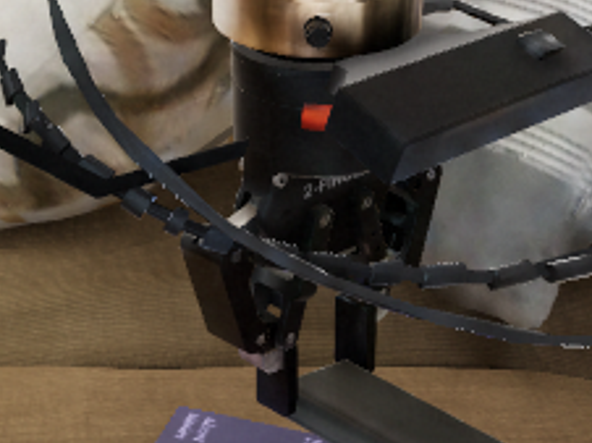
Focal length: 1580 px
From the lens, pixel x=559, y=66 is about 25.3 inches away.
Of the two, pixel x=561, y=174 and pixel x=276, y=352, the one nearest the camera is pixel x=276, y=352.
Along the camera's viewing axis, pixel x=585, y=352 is 39.7 inches out.
